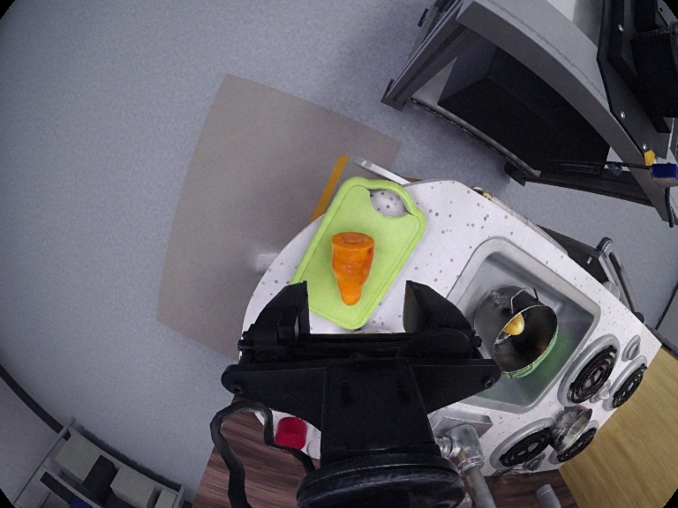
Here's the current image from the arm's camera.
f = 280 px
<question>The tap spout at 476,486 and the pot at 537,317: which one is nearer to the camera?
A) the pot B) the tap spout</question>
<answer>B</answer>
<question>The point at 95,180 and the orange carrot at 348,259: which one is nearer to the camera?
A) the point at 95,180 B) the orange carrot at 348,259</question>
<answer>B</answer>
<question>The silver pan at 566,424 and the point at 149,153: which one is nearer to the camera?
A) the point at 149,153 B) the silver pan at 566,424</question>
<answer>B</answer>
